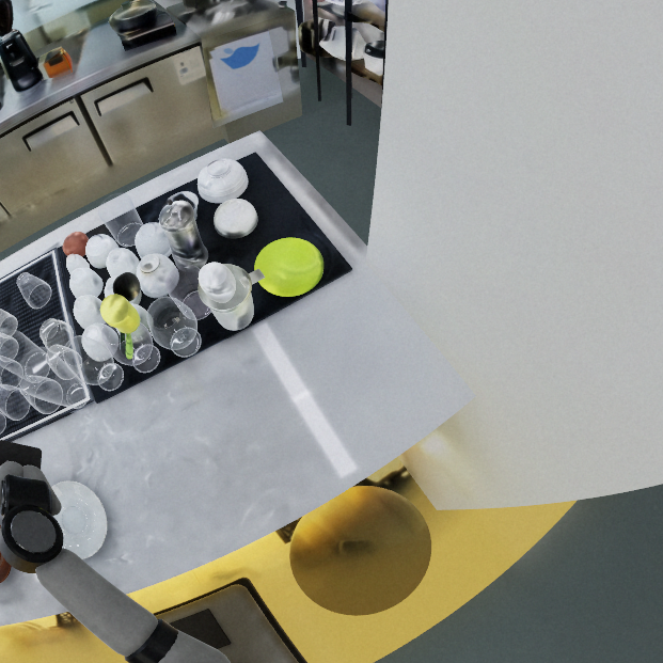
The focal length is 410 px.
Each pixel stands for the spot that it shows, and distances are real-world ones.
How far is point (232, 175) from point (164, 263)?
28.1cm

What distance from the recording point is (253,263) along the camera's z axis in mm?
850

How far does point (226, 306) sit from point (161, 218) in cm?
22.0

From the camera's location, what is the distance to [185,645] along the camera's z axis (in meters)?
0.31

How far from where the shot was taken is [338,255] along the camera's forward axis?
2.823 ft

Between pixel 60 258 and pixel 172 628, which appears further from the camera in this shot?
pixel 60 258

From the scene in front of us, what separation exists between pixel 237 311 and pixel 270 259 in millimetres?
193

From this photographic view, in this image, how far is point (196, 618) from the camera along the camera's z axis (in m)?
1.10

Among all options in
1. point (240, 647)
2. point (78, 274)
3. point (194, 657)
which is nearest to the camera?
point (194, 657)

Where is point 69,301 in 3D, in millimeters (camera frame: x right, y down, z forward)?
(-595, -45, 800)

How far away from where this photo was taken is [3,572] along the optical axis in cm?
53.2

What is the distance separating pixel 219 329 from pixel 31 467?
0.46 meters

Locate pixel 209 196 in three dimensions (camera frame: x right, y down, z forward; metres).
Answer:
(-0.291, -0.318, 0.907)

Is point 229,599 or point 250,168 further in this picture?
point 229,599

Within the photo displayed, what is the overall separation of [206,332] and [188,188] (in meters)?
0.41

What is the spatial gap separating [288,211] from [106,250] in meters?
0.44

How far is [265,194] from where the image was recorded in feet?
3.06

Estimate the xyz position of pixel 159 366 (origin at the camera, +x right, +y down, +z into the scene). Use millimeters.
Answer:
(-330, 78, 748)

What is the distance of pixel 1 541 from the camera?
10.69 inches

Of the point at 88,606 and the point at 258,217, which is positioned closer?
the point at 88,606

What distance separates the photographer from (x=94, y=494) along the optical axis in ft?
2.04

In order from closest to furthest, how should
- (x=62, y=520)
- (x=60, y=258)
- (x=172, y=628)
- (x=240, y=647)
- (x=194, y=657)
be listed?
(x=194, y=657)
(x=172, y=628)
(x=62, y=520)
(x=60, y=258)
(x=240, y=647)

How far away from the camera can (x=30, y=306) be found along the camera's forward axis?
790 millimetres
